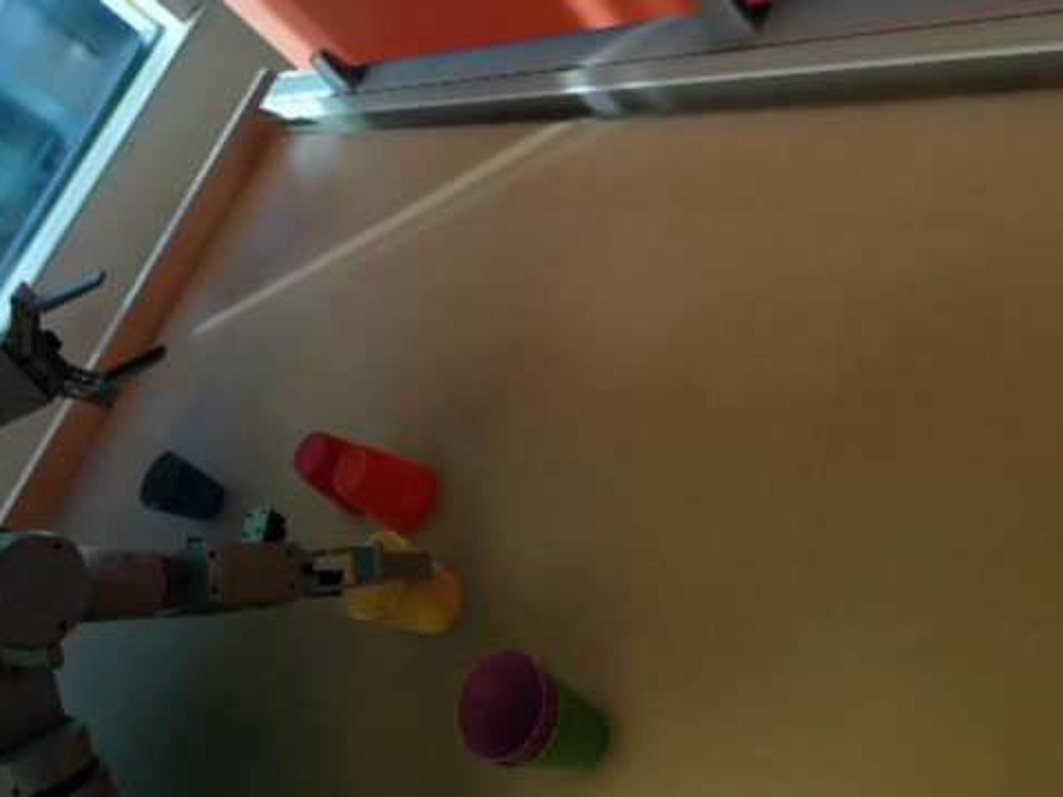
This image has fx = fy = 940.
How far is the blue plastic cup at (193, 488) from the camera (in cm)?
121.2
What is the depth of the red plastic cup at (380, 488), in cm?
94.0
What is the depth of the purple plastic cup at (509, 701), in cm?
67.1
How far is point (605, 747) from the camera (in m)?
0.70
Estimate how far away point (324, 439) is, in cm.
97.8
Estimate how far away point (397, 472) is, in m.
0.93
